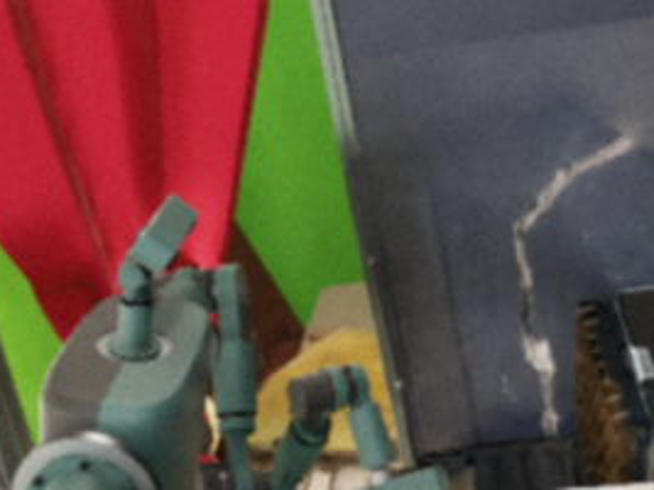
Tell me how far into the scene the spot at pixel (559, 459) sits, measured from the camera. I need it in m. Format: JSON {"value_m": 1.72}
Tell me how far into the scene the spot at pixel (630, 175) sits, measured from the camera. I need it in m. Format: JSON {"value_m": 1.71}
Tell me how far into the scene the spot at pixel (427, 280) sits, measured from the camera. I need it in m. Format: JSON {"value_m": 1.82}
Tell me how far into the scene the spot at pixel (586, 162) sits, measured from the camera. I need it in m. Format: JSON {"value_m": 1.71}
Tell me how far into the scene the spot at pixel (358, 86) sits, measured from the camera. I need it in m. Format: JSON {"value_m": 1.72}
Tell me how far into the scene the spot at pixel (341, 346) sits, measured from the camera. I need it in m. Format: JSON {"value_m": 3.14}
